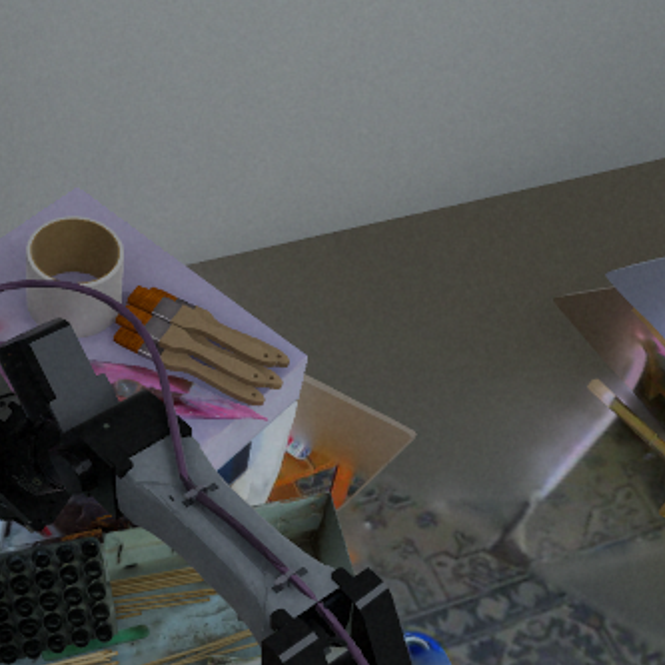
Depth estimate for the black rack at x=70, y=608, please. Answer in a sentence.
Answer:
The estimated depth of the black rack at x=70, y=608 from the camera is 134 cm.
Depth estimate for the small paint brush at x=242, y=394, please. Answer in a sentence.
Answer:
The estimated depth of the small paint brush at x=242, y=394 from the camera is 134 cm.
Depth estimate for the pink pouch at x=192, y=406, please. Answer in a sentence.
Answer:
The estimated depth of the pink pouch at x=192, y=406 from the camera is 133 cm.
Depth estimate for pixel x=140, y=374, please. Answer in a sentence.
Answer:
The estimated depth of pixel x=140, y=374 from the camera is 133 cm.
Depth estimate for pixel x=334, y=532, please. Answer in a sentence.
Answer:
The estimated depth of pixel x=334, y=532 from the camera is 139 cm.
